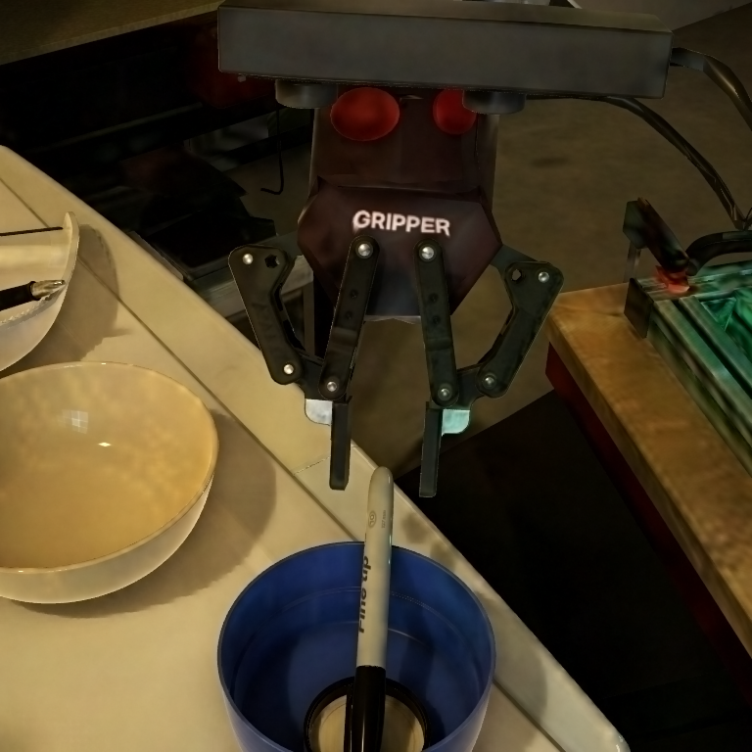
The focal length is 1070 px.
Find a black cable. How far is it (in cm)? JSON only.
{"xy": [728, 237], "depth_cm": 91.6}
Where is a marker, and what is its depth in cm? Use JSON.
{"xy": [382, 539], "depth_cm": 44.0}
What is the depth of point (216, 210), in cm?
181.4
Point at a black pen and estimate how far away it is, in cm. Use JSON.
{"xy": [8, 300], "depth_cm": 58.6}
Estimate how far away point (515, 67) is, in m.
0.338
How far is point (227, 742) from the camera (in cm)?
43.3
